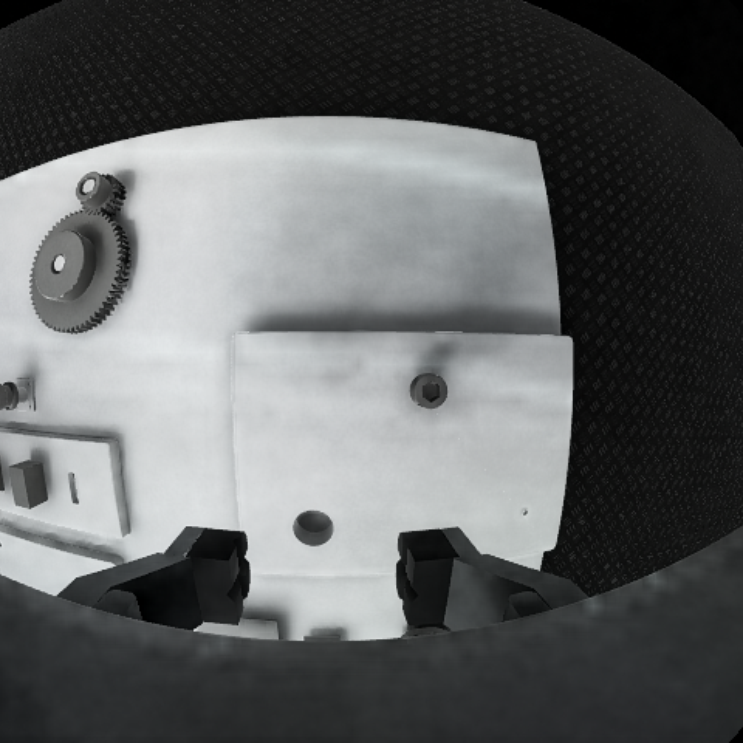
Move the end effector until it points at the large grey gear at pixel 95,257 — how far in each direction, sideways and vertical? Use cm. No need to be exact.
Approximately 11 cm left and 10 cm up.
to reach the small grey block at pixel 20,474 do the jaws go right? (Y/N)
N
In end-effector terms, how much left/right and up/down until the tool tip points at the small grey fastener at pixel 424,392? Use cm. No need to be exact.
Shift 4 cm right and 4 cm up.
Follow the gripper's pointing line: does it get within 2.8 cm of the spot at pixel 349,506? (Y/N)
Y
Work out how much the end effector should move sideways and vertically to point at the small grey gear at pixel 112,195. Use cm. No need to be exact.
10 cm left and 13 cm up, then it's aligned.
